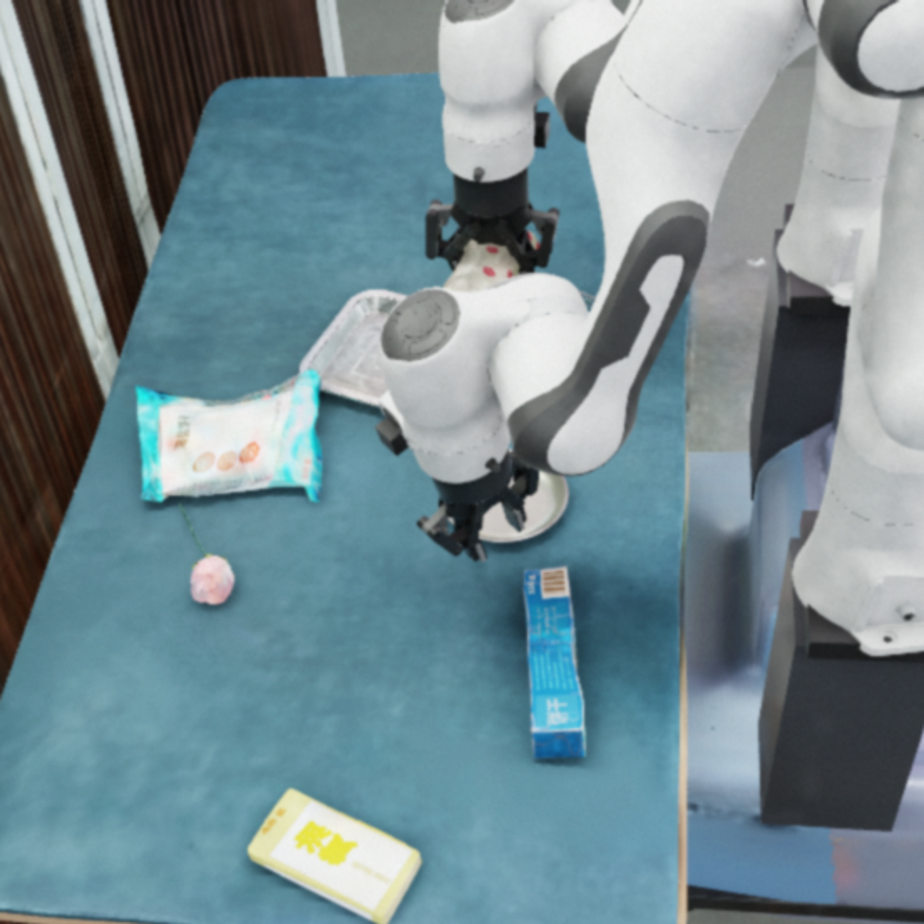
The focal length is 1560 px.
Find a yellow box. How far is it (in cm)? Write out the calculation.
Pixel: (308, 826)
Edges: (265, 820), (406, 890)
Apparent span = sqrt((406 - 265)^2 + (890 - 820)^2) = 157 px
Actual span: about 15.1 cm
Distance from the camera = focal length * actual span / apparent span = 1560 * 15.1 / 157 = 150.0 cm
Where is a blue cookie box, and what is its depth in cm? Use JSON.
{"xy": [554, 730], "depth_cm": 144.4}
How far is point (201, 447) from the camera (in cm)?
176.1
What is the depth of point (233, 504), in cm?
174.8
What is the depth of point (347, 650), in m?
1.598
